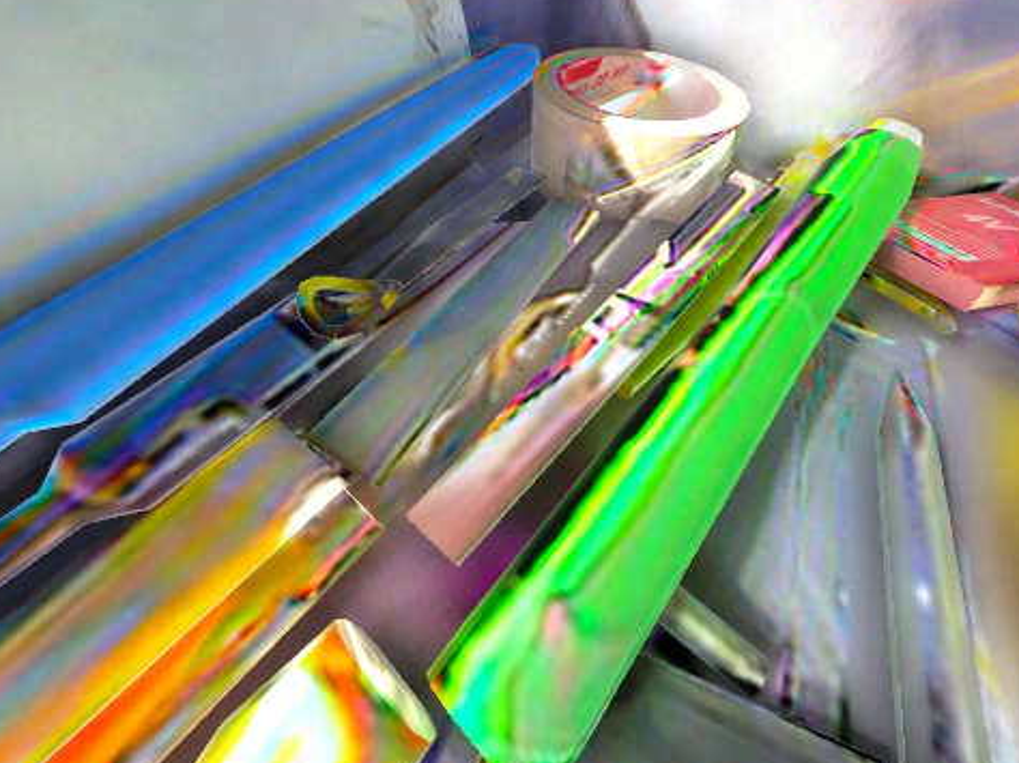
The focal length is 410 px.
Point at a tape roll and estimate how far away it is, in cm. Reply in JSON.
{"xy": [609, 151], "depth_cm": 8.6}
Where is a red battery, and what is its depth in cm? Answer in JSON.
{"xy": [966, 269], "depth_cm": 7.3}
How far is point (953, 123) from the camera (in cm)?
10.1
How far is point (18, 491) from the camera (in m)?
0.055
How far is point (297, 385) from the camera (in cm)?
6.1
